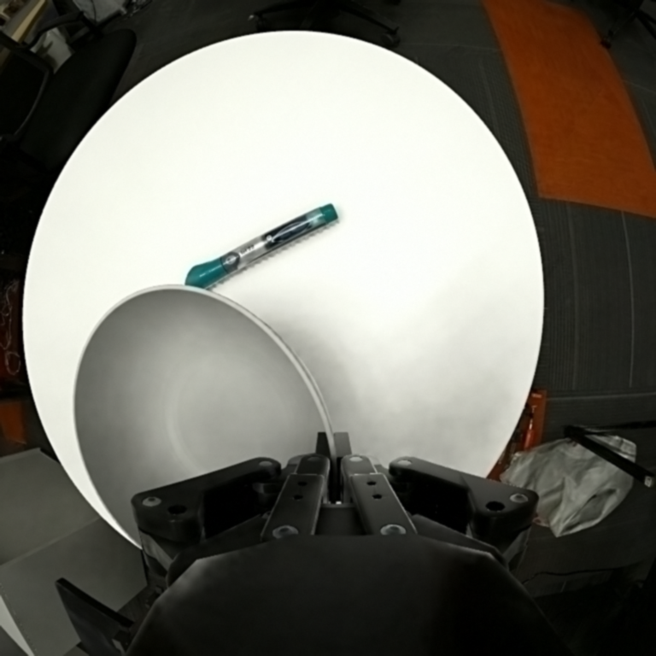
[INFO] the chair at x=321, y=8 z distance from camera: 87.9 centimetres
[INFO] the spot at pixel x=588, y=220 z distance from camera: 83.9 centimetres
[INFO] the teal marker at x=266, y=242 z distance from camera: 24.4 centimetres
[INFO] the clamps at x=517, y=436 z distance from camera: 84.8 centimetres
